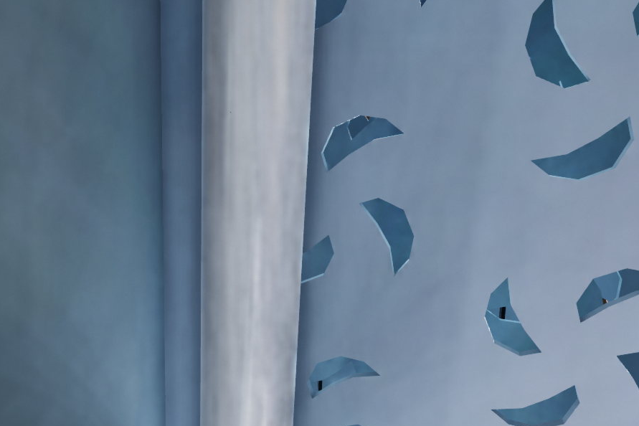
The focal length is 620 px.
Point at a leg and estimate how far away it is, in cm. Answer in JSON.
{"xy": [247, 8], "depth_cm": 8.1}
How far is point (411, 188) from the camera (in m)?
0.10
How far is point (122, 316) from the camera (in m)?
0.10
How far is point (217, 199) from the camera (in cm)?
9.0
